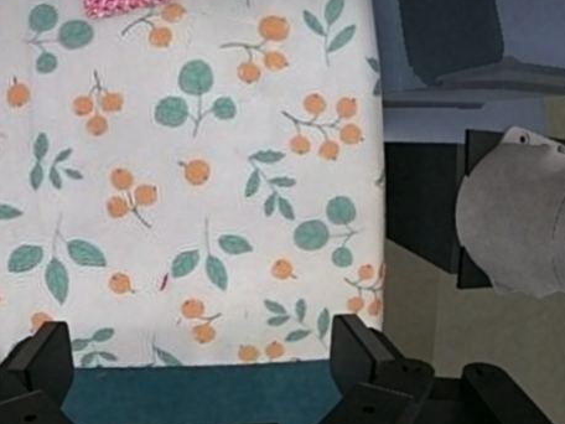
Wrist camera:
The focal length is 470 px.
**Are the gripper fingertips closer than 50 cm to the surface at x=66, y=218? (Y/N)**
Y

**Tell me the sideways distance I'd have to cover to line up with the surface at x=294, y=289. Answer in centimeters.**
9.2 cm to the right.

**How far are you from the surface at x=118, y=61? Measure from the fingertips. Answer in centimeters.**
Around 33.5 cm, I'd say.

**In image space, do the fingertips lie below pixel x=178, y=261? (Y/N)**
Y.

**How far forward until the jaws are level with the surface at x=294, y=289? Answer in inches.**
11.4 in in the pointing direction.

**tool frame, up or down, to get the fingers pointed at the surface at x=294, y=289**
The gripper should go down.

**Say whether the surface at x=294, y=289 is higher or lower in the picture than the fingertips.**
The surface at x=294, y=289 is higher in the picture.

